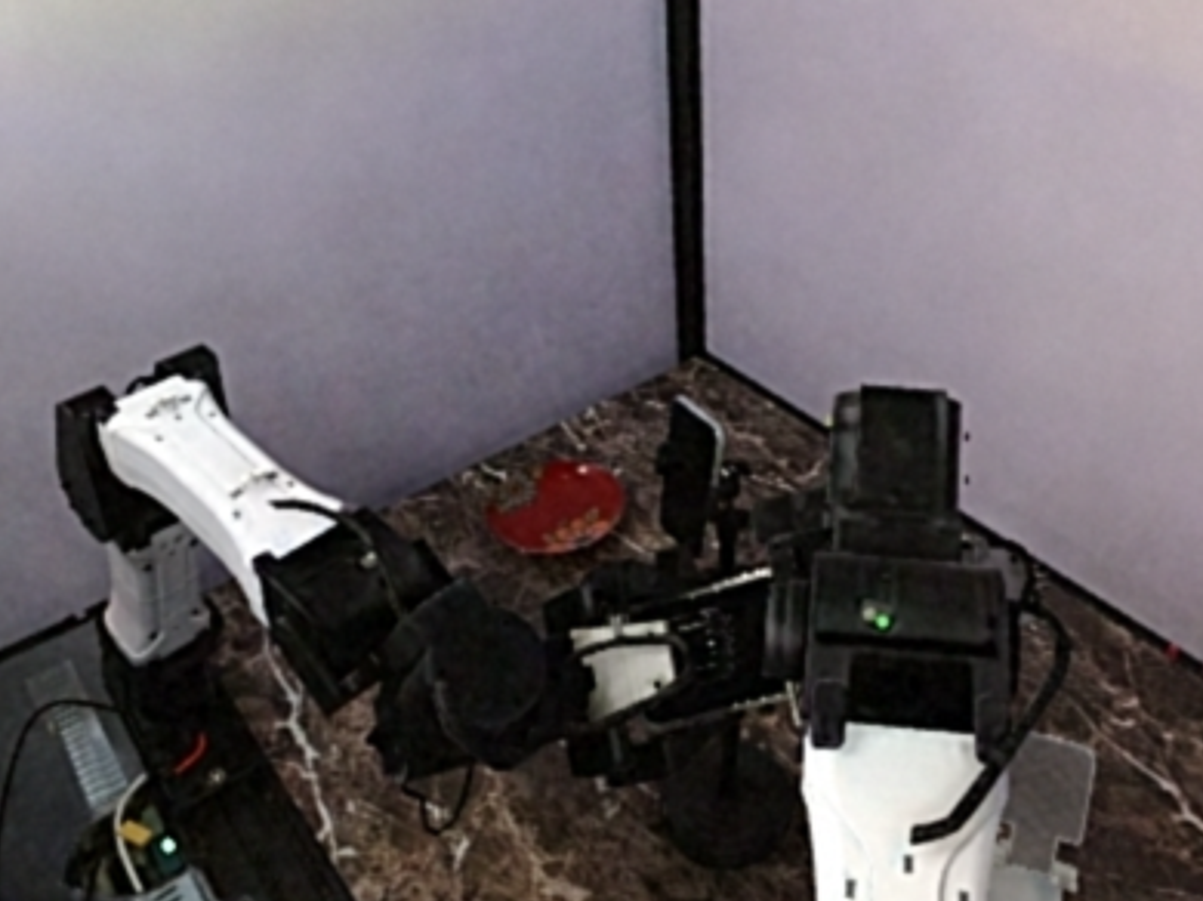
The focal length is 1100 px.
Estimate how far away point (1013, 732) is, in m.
0.339
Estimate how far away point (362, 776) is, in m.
0.961
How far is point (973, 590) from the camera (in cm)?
37.0
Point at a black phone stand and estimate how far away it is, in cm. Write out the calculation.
Position in the image: (732, 822)
Edges: (679, 853), (779, 762)
Size in the image = sqrt((779 - 679)**2 + (853 - 762)**2) = 135 px
Real size ~ 11.4 cm
Depth = focal length * real size / size in the image = 1100 * 11.4 / 135 = 92.9 cm
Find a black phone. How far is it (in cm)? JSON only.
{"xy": [704, 452], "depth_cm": 96.8}
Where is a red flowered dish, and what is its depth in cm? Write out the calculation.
Position in the image: (519, 504)
Edges: (485, 507), (622, 507)
Size in the image = 622 - 485 = 137 px
Real size ~ 15.5 cm
Depth = focal length * real size / size in the image = 1100 * 15.5 / 137 = 124.5 cm
